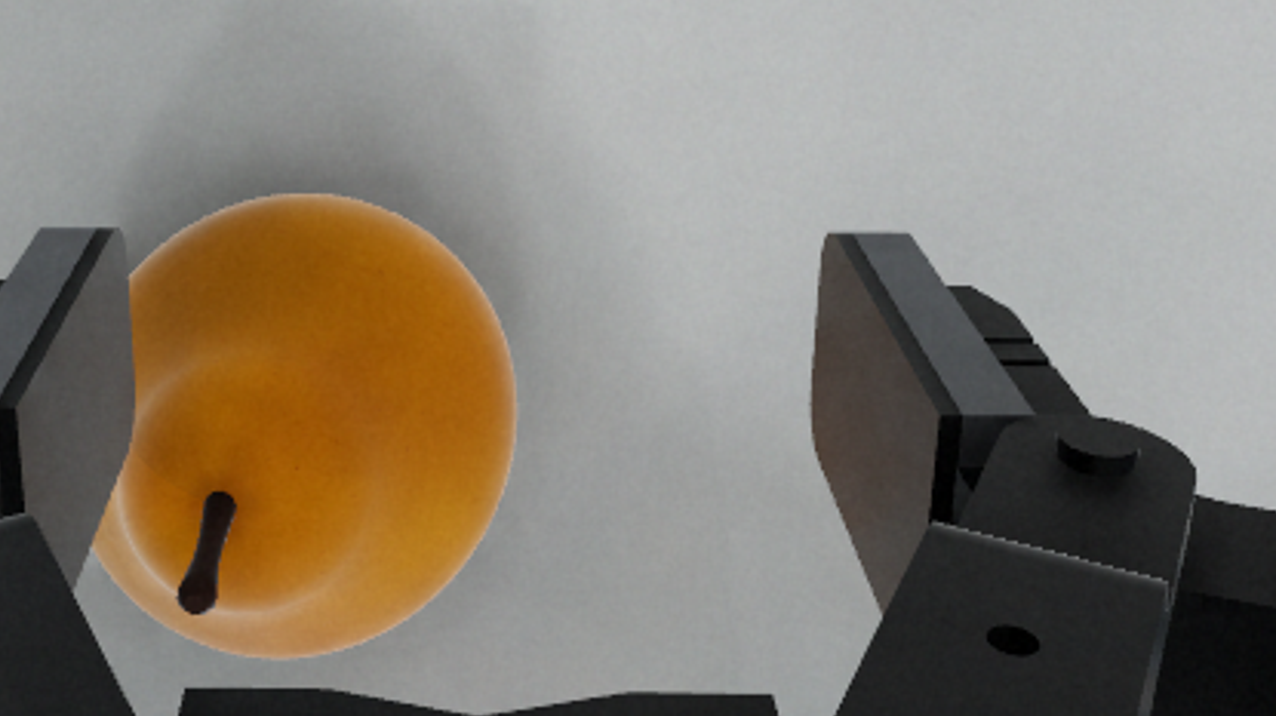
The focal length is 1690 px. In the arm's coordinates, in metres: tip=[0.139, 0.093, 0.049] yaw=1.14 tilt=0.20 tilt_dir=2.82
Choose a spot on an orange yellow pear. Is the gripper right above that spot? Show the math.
Orange yellow pear: pixel (336, 527)
Where the gripper would land: (484, 147)
Error right in the image ≈ -0.017 m
Error up in the image ≈ -0.039 m
Image right, in the arm's axes = (cos(yaw), sin(yaw)) = (cos(1.14), sin(1.14)) = (0.418, 0.909)
Image up, in the arm's axes = (-sin(yaw), cos(yaw)) = (-0.909, 0.418)
Move = error right · image right + error up · image up = -0.017 · (0.418, 0.909) + (-0.039) · (-0.909, 0.418) = (0.028, -0.032) m
Goal = tip + move = (0.139, 0.093) + (0.028, -0.032) = (0.167, 0.061) m
Length of the move = √(0.028² + (-0.032)²) = 0.043 m
Lined up (within 0.02 m)? 0.043 ≥ 0.02, so no
